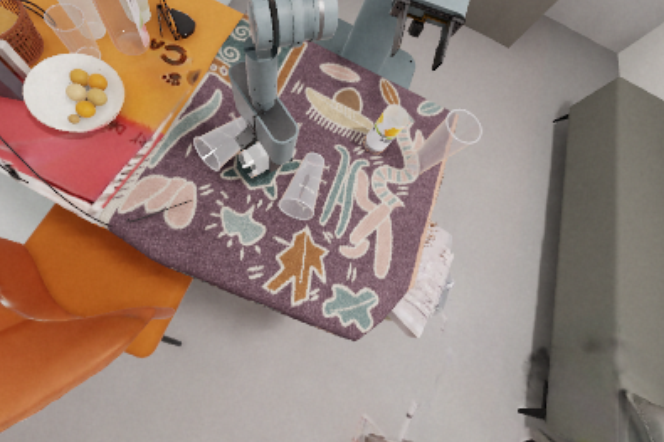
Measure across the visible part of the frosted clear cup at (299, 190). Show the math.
True span ≈ 14.9 cm
Edges: (294, 218), (308, 153)
Span in pixels = √((308 − 294)² + (218 − 153)²) = 66 px
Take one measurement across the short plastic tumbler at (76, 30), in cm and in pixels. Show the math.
True span ≈ 6.9 cm
Edges: (62, 42), (87, 22)
Span in pixels = √((87 − 62)² + (42 − 22)²) = 32 px
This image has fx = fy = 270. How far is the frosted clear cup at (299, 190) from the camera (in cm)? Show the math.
Depth = focal length × true span ÷ span in pixels = 270 × 14.9 ÷ 66 = 61.0 cm
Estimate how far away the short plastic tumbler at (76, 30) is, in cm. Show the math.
Depth = focal length × true span ÷ span in pixels = 270 × 6.9 ÷ 32 = 58.2 cm
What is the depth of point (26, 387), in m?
0.40
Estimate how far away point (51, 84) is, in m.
0.60
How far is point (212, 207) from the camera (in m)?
0.59
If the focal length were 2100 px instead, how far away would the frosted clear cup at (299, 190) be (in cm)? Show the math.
Depth = focal length × true span ÷ span in pixels = 2100 × 14.9 ÷ 66 = 474.1 cm
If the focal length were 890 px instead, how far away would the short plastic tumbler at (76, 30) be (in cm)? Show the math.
Depth = focal length × true span ÷ span in pixels = 890 × 6.9 ÷ 32 = 191.9 cm
